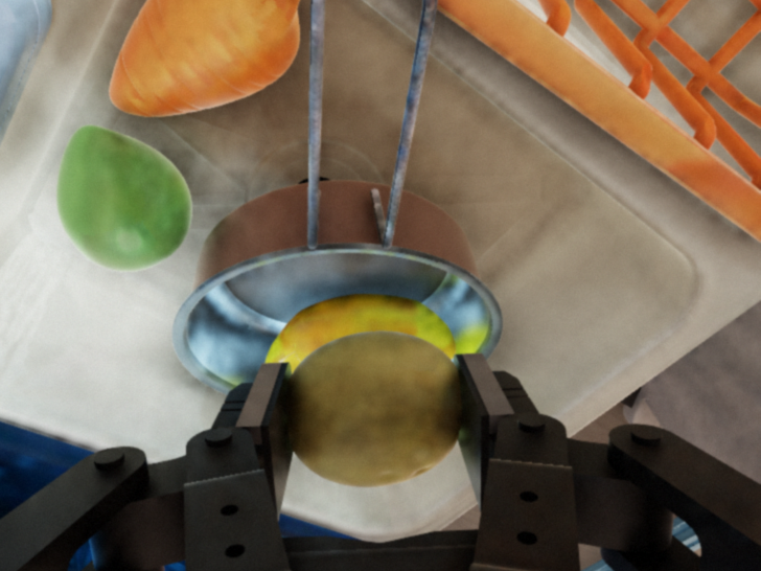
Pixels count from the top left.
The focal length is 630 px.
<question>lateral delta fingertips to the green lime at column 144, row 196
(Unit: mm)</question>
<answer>Approximately 59 mm left.</answer>
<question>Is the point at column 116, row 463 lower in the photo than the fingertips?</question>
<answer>Yes.</answer>
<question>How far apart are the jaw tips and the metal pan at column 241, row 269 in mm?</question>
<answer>I'd put it at 46 mm.</answer>
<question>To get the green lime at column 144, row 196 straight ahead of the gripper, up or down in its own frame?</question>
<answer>Go up.</answer>
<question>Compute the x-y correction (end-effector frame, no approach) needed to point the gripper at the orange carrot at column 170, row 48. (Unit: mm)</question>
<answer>Shift 47 mm left and 83 mm up.</answer>
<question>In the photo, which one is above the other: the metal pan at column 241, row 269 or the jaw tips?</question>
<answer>In the photo, the metal pan at column 241, row 269 is above the jaw tips.</answer>
